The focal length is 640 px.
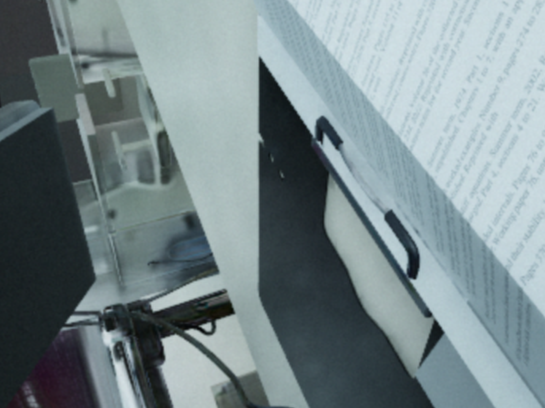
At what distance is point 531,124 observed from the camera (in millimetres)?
157

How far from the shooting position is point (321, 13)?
0.25 meters

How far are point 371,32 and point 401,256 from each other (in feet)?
0.32

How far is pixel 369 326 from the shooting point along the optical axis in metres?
0.34

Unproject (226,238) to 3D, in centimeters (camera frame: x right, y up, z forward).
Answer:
(-4.6, -3.6, 68.8)

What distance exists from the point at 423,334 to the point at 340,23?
0.15m

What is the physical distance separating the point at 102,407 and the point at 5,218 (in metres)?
0.80

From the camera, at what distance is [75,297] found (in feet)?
0.32

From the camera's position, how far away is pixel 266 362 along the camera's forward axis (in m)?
0.65

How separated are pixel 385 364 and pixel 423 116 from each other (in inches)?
7.07

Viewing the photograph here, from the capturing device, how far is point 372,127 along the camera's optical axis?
0.782 ft

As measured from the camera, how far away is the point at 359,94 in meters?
0.23

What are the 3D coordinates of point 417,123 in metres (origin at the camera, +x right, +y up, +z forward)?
(0.046, 0.026, 0.200)

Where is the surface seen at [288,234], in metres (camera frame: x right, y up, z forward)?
(0.012, -0.021, 0.450)

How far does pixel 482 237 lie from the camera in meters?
0.18

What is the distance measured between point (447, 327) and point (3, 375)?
0.641 ft

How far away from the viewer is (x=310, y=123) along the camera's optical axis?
33.3 cm
